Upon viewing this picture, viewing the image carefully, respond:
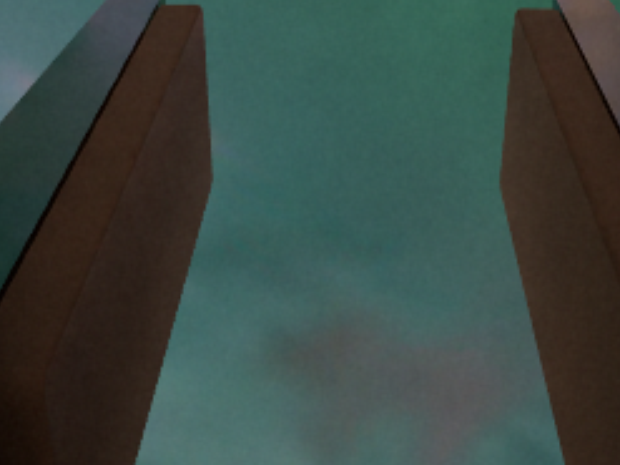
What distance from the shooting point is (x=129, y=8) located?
0.254ft

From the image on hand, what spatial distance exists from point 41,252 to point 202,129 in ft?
0.11

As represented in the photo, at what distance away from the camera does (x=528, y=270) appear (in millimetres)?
71

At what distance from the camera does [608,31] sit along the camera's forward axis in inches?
2.87

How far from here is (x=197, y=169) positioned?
3.11 inches

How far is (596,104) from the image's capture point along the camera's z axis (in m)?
0.06

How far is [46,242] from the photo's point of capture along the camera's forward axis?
4.9cm

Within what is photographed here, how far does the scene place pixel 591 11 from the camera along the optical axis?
0.08 m

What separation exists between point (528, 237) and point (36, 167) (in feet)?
0.11

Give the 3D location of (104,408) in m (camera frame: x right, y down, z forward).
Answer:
(-0.010, 0.008, 0.051)

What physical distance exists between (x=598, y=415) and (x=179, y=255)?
0.104 feet

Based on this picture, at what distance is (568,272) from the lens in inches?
2.27

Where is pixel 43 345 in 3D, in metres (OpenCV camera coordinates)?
(-0.010, 0.004, 0.042)

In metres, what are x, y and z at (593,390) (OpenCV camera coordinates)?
(0.013, 0.008, 0.051)

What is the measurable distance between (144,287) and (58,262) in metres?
0.01

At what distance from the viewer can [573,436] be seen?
0.06 meters

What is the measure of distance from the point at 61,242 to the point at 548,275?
0.096ft
